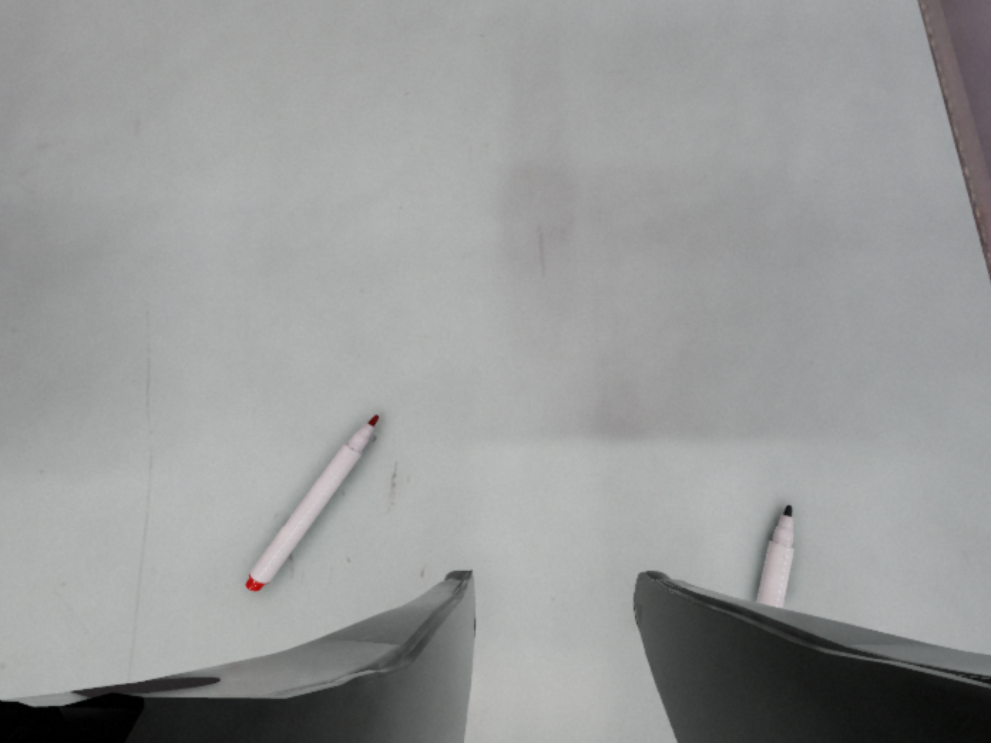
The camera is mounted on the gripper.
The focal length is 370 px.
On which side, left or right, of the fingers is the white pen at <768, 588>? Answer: right
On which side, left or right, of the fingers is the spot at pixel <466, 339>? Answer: left
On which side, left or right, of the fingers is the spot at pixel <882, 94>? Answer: right
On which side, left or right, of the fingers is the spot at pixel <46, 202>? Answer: left
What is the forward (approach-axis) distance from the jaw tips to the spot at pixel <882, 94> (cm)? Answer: ~20.2cm
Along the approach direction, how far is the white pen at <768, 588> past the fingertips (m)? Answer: ~0.046m
